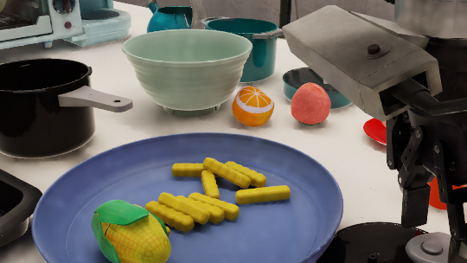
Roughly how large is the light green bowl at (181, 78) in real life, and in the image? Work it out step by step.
Physical span ≈ 13.2 cm
Endpoints: (135, 73), (241, 73)
Apparent span = 241 − 135 = 106 px
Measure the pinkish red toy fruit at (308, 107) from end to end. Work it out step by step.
Physical span ≈ 5.3 cm
Endpoints: (299, 122), (322, 88)
Apparent span = √((322 − 299)² + (122 − 88)²) = 41 px
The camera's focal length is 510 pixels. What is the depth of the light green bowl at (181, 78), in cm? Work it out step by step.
Distance from the camera = focal length × physical span / apparent span = 510 × 13.2 / 106 = 63.5 cm
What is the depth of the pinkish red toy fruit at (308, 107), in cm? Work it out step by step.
Distance from the camera = focal length × physical span / apparent span = 510 × 5.3 / 41 = 65.9 cm
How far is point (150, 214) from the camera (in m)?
0.390
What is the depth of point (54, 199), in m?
0.430
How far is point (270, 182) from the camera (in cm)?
51.2
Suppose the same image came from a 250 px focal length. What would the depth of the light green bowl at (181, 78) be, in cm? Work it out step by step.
Distance from the camera = focal length × physical span / apparent span = 250 × 13.2 / 106 = 31.1 cm
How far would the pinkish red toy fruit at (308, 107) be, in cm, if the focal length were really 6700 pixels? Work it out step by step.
Distance from the camera = focal length × physical span / apparent span = 6700 × 5.3 / 41 = 866.1 cm
